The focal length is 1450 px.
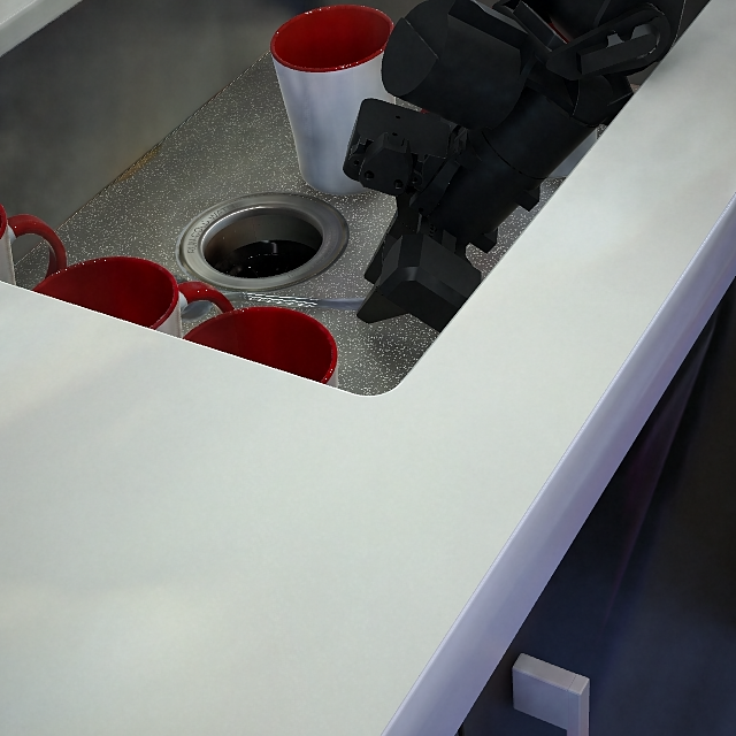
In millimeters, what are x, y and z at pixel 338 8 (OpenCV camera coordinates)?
(-21, -261, 1053)

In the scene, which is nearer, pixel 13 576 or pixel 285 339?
pixel 13 576

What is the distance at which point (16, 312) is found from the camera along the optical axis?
0.703m

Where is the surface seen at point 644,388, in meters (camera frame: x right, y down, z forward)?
(0.128, 0.009, 0.672)

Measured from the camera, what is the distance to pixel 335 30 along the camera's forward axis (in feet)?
3.489

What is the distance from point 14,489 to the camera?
60.8cm

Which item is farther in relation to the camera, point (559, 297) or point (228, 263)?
point (228, 263)

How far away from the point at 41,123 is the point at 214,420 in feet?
1.491

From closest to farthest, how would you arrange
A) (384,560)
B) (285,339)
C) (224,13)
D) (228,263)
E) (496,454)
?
(384,560) → (496,454) → (285,339) → (228,263) → (224,13)

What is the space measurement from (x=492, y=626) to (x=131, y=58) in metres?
0.645

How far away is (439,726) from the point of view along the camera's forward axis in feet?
1.793

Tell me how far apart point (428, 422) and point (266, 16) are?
68.7 centimetres

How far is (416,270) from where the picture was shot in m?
0.835

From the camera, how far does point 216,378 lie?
65.1 cm

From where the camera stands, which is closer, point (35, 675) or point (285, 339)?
point (35, 675)

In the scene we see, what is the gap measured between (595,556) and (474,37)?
0.290 metres

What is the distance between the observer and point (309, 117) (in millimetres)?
1026

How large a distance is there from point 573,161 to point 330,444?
0.505 m

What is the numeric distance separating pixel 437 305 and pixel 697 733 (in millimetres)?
462

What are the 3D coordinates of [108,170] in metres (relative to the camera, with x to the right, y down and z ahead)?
(-0.195, -0.148, 1.088)

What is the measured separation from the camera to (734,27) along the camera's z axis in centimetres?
85.6

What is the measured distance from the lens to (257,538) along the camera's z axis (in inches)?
22.59

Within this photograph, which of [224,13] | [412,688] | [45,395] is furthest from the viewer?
[224,13]
